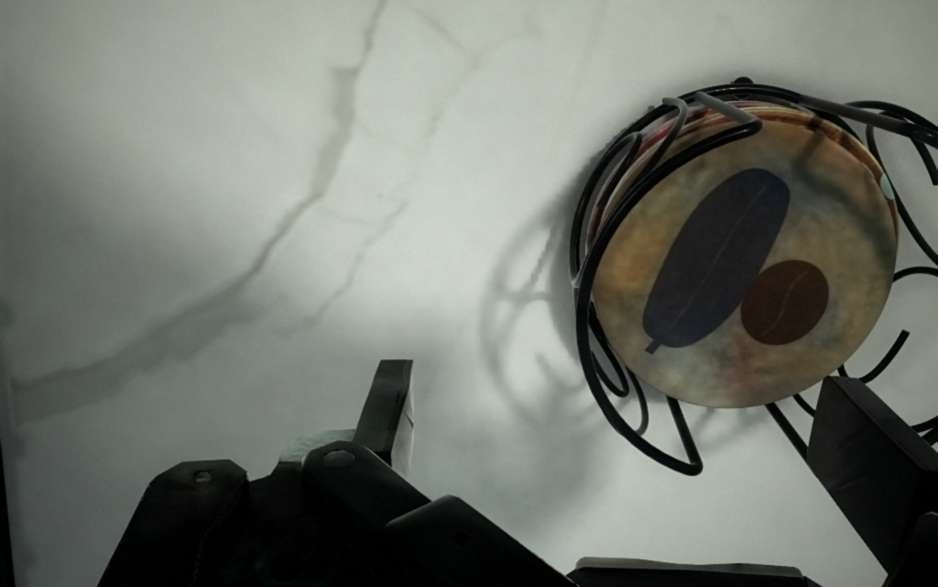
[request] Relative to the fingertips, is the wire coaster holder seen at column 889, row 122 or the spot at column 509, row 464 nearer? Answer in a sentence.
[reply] It's the wire coaster holder seen at column 889, row 122 that's closer.
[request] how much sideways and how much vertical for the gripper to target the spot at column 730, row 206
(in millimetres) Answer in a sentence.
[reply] Translate 51 mm to the right and 22 mm up.
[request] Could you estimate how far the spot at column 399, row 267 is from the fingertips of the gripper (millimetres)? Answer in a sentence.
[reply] The gap is 136 mm.
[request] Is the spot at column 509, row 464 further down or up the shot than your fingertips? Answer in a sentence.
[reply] In the shot, the spot at column 509, row 464 appears further down.
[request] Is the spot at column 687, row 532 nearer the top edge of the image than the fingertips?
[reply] No.
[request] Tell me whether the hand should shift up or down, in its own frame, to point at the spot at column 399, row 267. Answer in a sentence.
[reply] In the end effector's frame, pointing straight at the spot at column 399, row 267 requires the gripper to move down.
